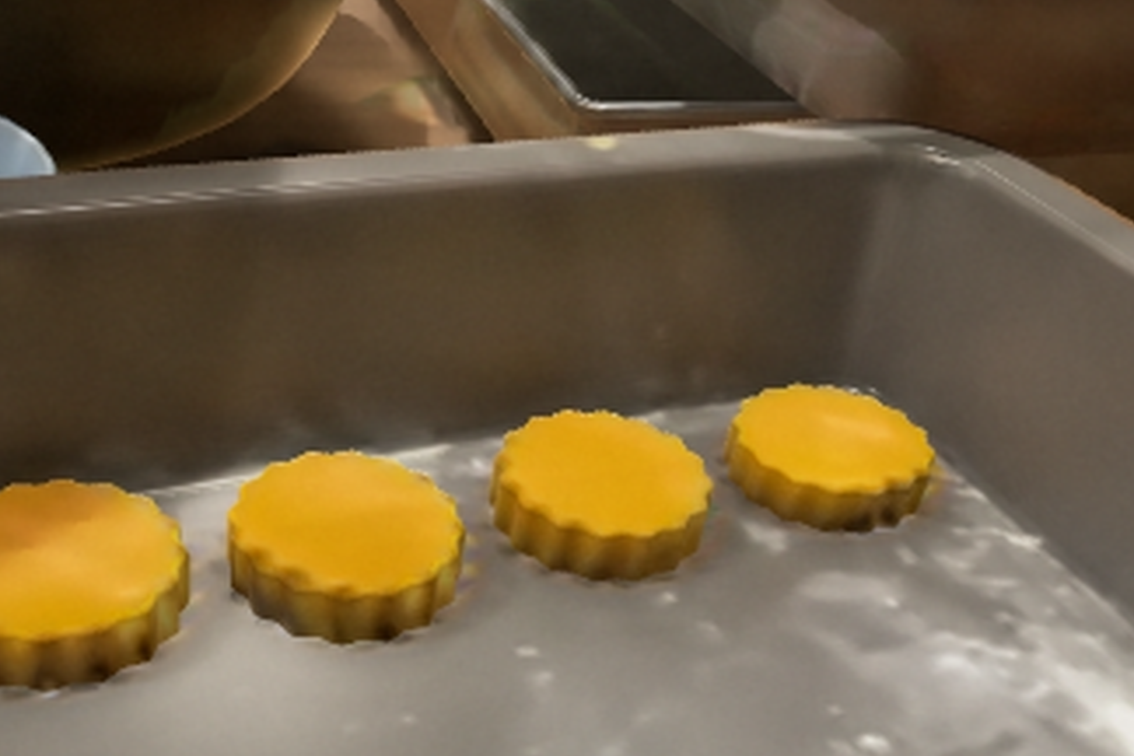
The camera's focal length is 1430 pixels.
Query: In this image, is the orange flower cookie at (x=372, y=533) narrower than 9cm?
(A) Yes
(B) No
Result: A
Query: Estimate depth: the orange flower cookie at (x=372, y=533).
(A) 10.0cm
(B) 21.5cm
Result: B
